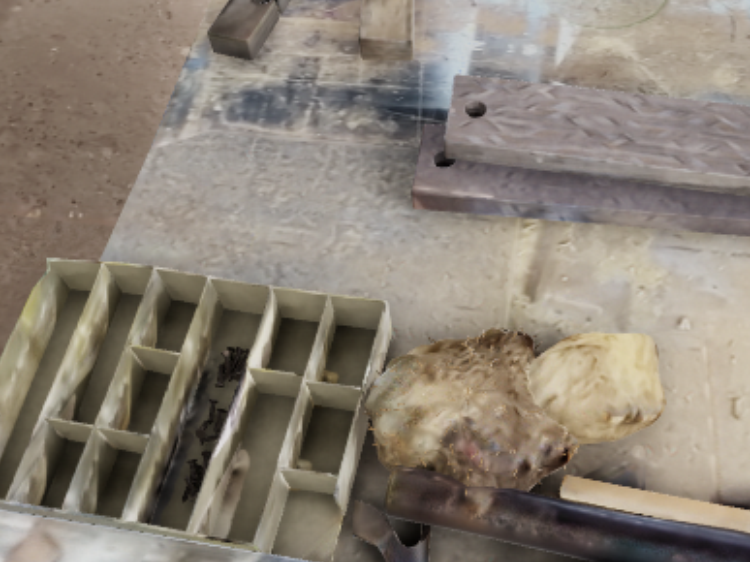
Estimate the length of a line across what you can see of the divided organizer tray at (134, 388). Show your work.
True span ≈ 17.2 cm
Opposite edges: (151, 532), (195, 273)
Span in the image = √((195 - 151)² + (532 - 273)²) = 263 px
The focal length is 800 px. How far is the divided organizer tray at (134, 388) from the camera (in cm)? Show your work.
Distance = focal length × true span / span in the image = 800 × 17.2 / 263 = 52.3 cm
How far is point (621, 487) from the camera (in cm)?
46.2
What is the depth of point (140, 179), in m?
0.64
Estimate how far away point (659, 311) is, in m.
0.54
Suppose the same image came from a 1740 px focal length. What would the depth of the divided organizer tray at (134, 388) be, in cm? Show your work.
Distance = focal length × true span / span in the image = 1740 × 17.2 / 263 = 113.8 cm
